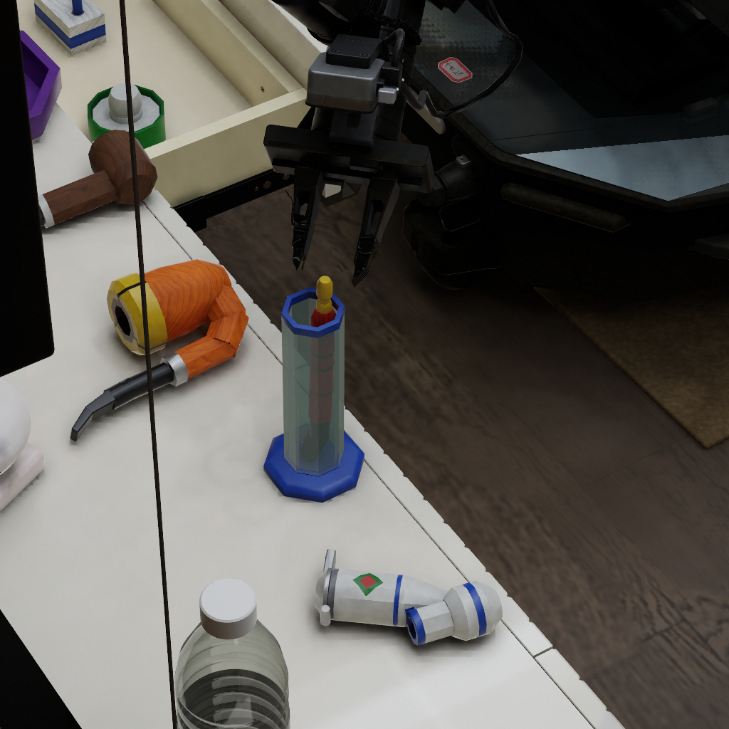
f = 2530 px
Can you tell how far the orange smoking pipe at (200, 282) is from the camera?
Approximately 178 cm.
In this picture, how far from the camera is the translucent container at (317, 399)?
Approximately 165 cm.
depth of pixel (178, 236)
Approximately 188 cm.
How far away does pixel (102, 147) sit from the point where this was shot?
Approximately 190 cm.
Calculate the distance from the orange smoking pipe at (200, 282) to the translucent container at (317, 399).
Approximately 18 cm.
